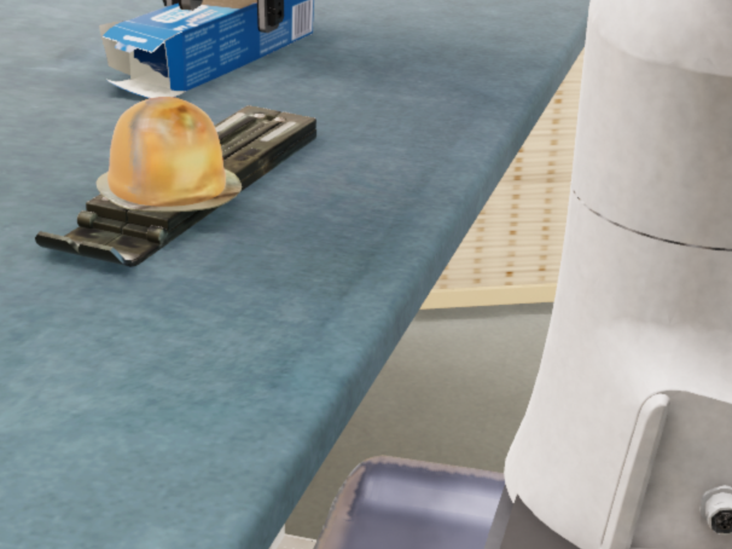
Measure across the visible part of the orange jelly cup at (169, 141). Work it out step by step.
Actual size ≈ 7.1 cm
Edge pixels: (169, 97), (169, 211)
Apparent size = 211 - 97 = 114 px
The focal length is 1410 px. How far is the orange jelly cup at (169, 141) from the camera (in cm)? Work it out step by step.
Distance from the camera = focal length · actual size / apparent size = 1410 · 7.1 / 114 = 87.8 cm
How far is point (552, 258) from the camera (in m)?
2.361
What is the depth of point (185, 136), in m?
0.838
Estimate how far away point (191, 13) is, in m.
1.108
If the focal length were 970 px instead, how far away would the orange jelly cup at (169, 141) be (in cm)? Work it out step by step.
Distance from the camera = focal length · actual size / apparent size = 970 · 7.1 / 114 = 60.4 cm
